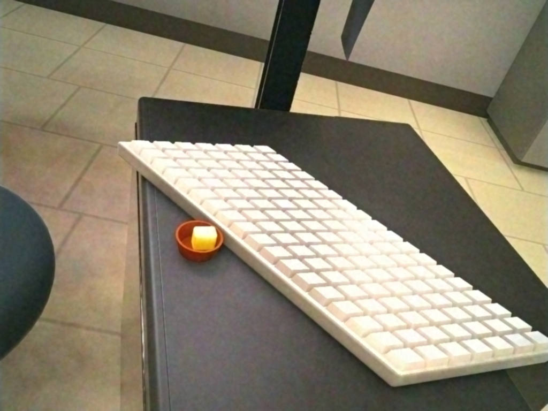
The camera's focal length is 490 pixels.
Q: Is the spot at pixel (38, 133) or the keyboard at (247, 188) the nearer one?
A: The keyboard at (247, 188) is nearer.
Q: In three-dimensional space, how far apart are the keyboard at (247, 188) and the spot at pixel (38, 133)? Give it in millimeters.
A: Best guess: 1114 millimetres.
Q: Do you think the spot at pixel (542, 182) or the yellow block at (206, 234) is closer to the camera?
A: The yellow block at (206, 234), by the look of it.
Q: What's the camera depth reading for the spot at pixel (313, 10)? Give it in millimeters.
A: About 692 millimetres from the camera.
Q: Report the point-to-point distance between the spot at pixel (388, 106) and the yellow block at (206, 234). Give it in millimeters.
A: Somewhere around 1848 millimetres.
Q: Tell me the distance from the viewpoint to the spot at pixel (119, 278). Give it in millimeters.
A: Its depth is about 1046 millimetres.
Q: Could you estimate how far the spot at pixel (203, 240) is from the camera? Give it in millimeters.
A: Estimated at 430 millimetres.
